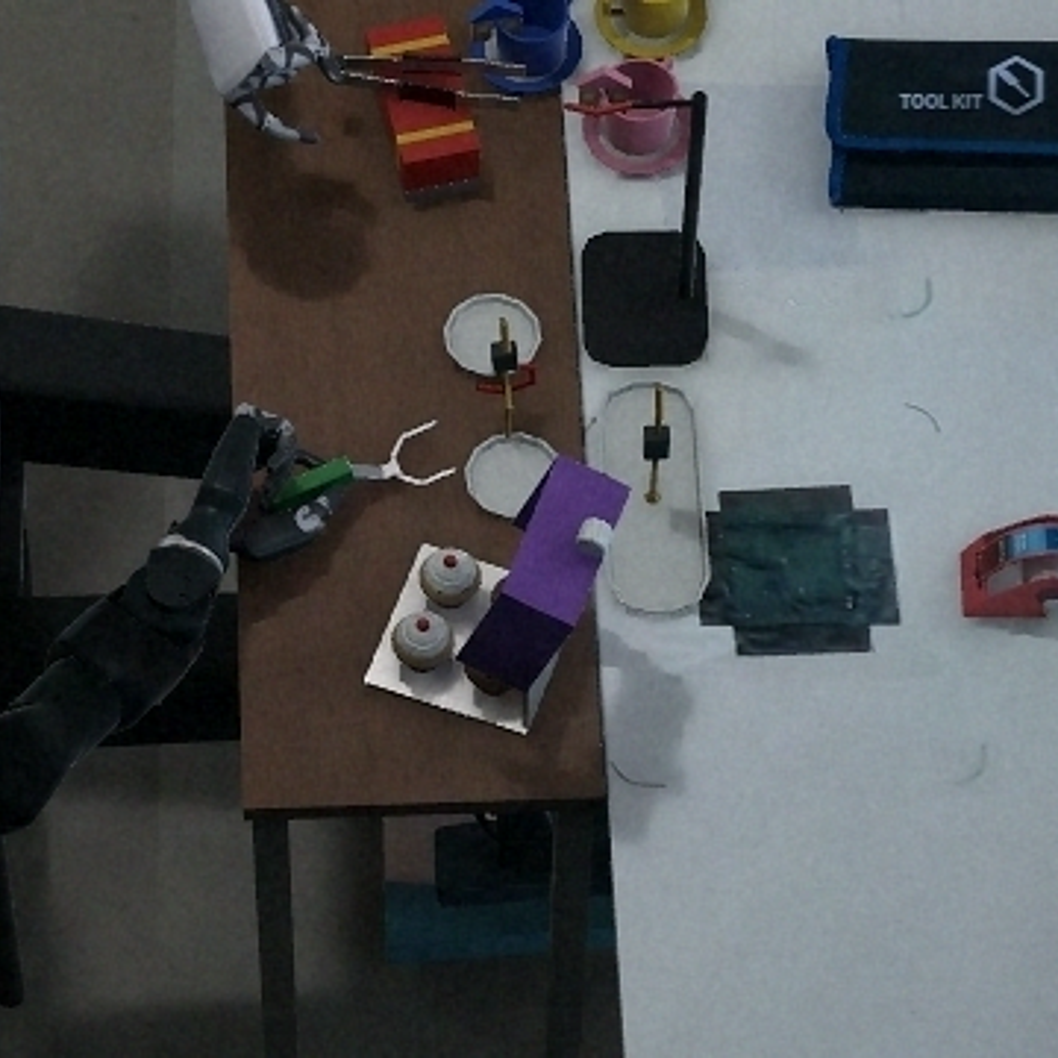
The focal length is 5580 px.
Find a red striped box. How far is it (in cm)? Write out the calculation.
Position in the image: (451, 139)
Edge pixels: (390, 144), (472, 121)
Span in pixels = √((472 − 390)² + (144 − 121)²) = 85 px
Physical span ≈ 6.9 cm
Distance from the camera = focal length × physical span / span in pixels = 5580 × 6.9 / 85 = 453.0 cm
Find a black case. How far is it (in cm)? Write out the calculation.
Position in the image: (927, 92)
Edge pixels: (957, 211), (961, 41)
Span in pixels = √((961 − 957)² + (211 − 41)²) = 170 px
Physical span ≈ 14.6 cm
Distance from the camera = focal length × physical span / span in pixels = 5580 × 14.6 / 170 = 479.2 cm
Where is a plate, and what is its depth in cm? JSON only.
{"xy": [509, 336], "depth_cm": 445.4}
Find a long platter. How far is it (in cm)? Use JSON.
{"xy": [639, 574], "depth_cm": 433.8}
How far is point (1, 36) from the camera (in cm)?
554.2
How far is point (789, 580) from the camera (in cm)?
433.3
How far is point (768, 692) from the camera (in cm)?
428.4
